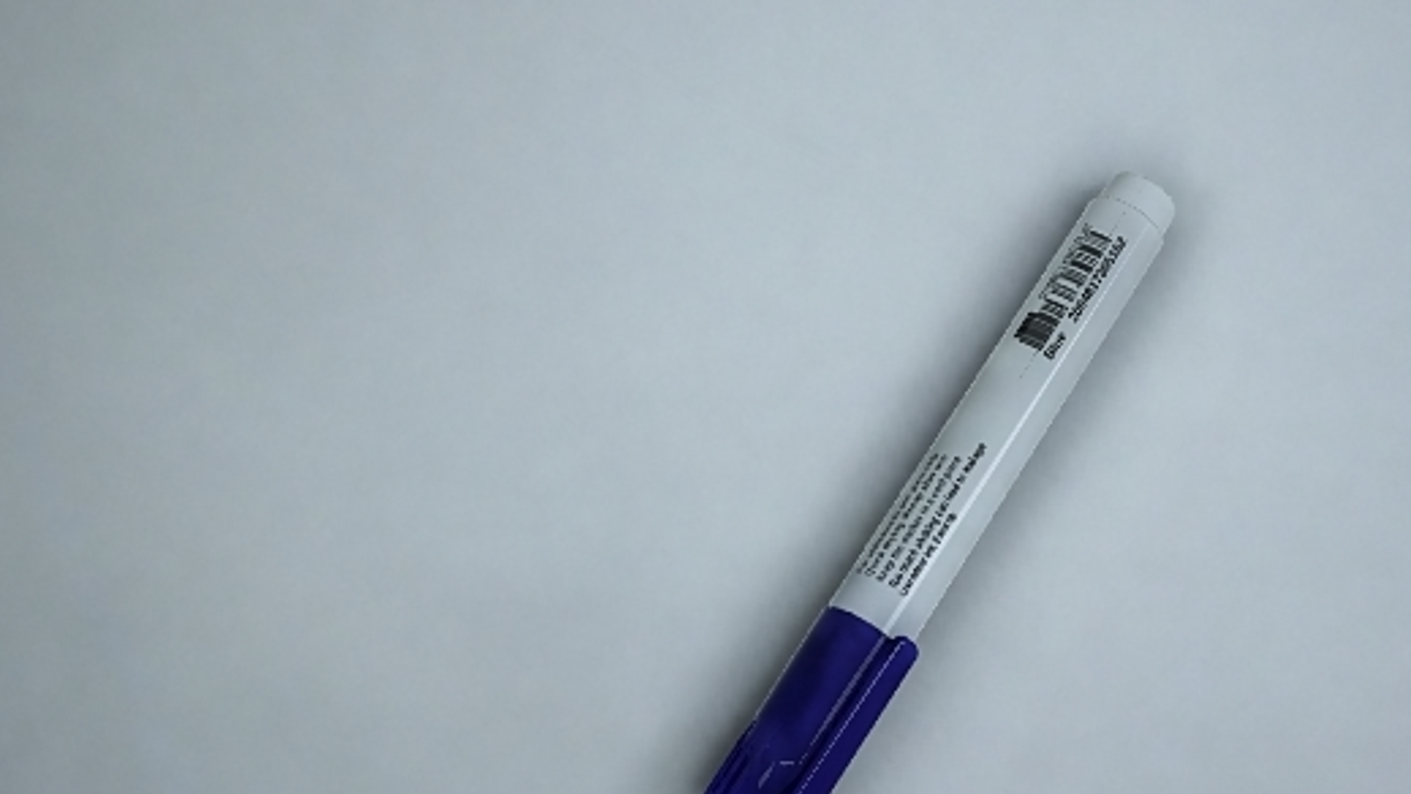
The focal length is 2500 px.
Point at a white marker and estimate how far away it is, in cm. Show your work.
Location: (925, 518)
Opposite edges: (973, 381), (1046, 428)
Span in the image = sqrt((1046 - 973)^2 + (428 - 381)^2) = 87 px
Physical span: about 1.4 cm
Depth = focal length * physical span / span in the image = 2500 * 1.4 / 87 = 40.2 cm
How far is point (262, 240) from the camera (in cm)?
40.3
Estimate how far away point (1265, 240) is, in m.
0.449
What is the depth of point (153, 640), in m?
0.386
